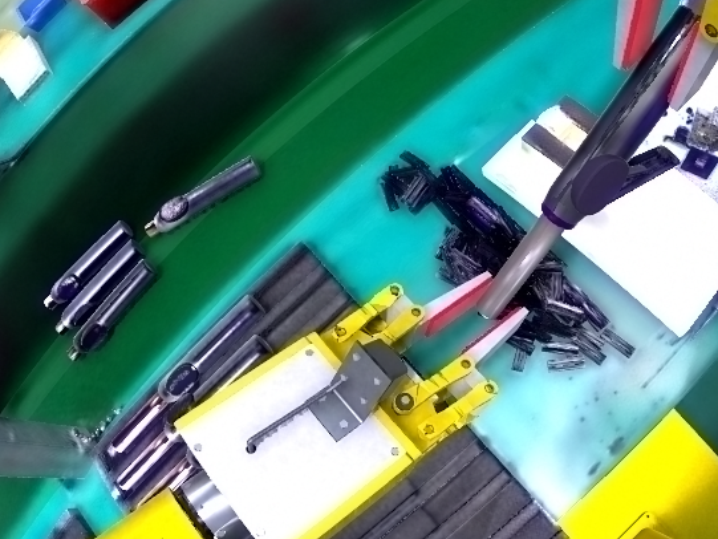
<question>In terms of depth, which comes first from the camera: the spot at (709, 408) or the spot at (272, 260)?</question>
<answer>the spot at (272, 260)</answer>
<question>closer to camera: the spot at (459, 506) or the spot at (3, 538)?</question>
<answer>the spot at (459, 506)</answer>
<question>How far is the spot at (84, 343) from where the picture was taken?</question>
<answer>around 55.7 centimeters</answer>
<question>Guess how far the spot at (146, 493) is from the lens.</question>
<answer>around 48.1 centimeters</answer>
